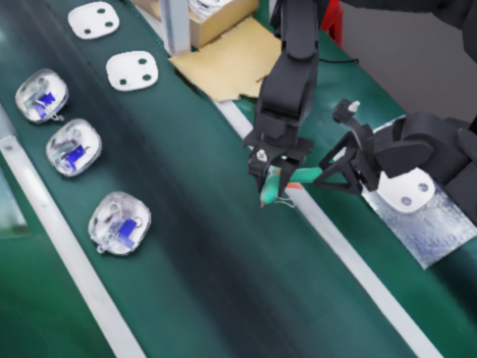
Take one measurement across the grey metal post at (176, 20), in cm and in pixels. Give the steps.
Real size ≈ 5.9 cm
Opposite edges: (162, 22), (189, 20)
Size in pixels = √((189 − 162)² + (22 − 20)²) = 27 px
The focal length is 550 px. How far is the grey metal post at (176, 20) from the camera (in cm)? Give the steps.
Depth = focal length × real size ÷ size in pixels = 550 × 5.9 ÷ 27 = 120.2 cm
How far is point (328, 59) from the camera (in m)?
1.28
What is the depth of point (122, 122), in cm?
119.7
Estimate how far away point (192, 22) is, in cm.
122.1
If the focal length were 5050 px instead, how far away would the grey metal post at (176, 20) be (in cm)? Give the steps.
Depth = focal length × real size ÷ size in pixels = 5050 × 5.9 ÷ 27 = 1103.5 cm
